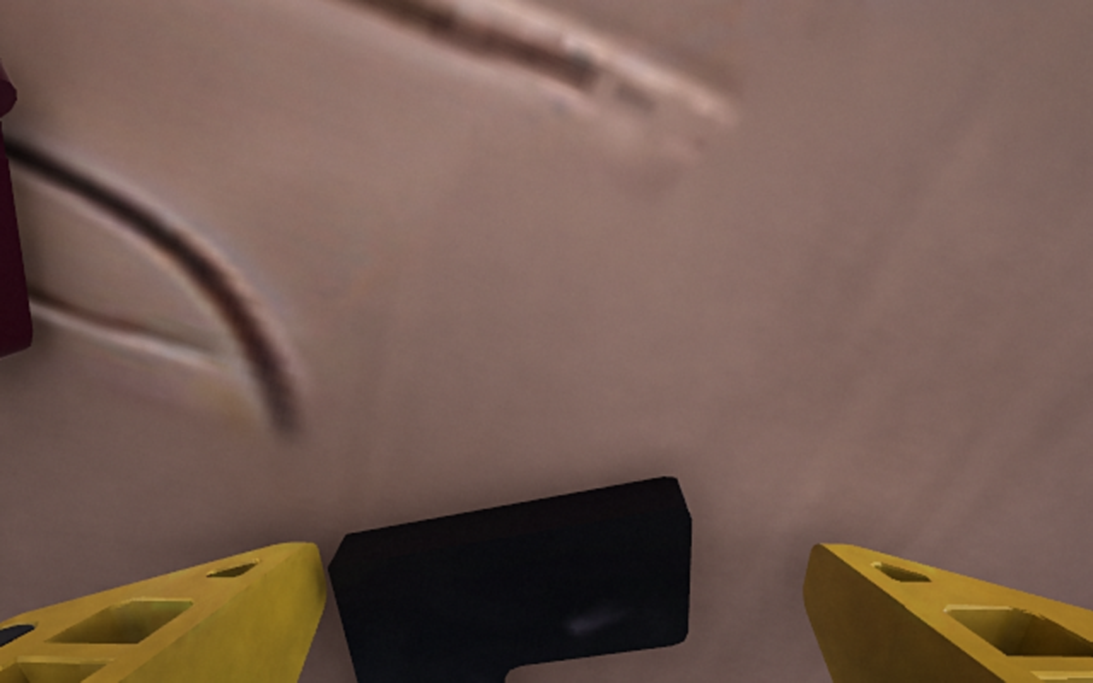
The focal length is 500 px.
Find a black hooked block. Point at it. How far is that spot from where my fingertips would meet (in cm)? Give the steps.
Where the fingertips would meet: at (557, 565), depth ≈ 8.9 cm
Black hooked block: at (472, 601), depth ≈ 8.8 cm
Ahead = object depth − fingertip depth = 8.8 − 8.9 = -0.1 cm
Right of the fingertips ≈ -1.5 cm
Down from the fingertips ≈ 0.6 cm
Straight-line distance = √(ahead² + right² + down²) = √((-0.1)² + (-1.5)² + 0.6²) = 1.6 cm
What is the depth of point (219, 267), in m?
0.075
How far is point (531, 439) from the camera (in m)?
0.086
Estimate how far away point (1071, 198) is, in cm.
6.9
